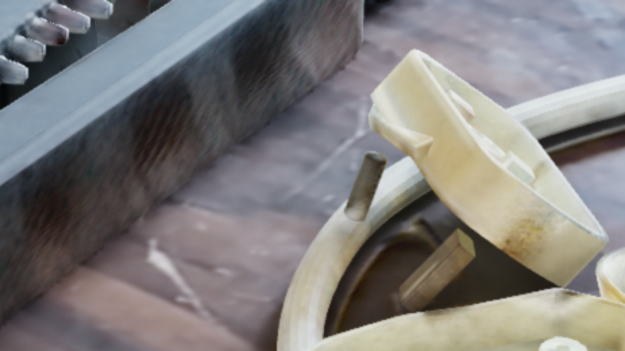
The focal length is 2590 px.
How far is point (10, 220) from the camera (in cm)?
48.4
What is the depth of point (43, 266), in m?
0.498
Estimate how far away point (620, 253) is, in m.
0.487
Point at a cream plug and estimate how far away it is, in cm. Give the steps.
Position in the image: (481, 181)
Opposite edges: (391, 72), (585, 266)
Span in the image = sqrt((585 - 391)^2 + (266 - 72)^2) = 274 px
Real span ≈ 5.2 cm
Distance from the camera = focal length * real span / span in the image = 2590 * 5.2 / 274 = 49.2 cm
